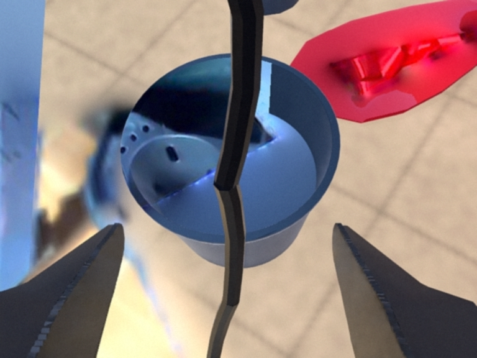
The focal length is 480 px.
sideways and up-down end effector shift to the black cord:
right 1 millimeter; up 16 millimeters
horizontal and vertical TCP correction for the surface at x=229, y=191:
right 0 millimeters; up 4 millimeters
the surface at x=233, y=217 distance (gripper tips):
20 millimeters
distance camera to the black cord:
105 millimeters
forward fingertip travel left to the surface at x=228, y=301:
37 millimeters
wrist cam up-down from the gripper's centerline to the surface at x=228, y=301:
down 48 millimeters
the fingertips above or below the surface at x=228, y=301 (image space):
above
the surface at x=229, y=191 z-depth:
113 millimeters
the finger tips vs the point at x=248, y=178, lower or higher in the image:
lower
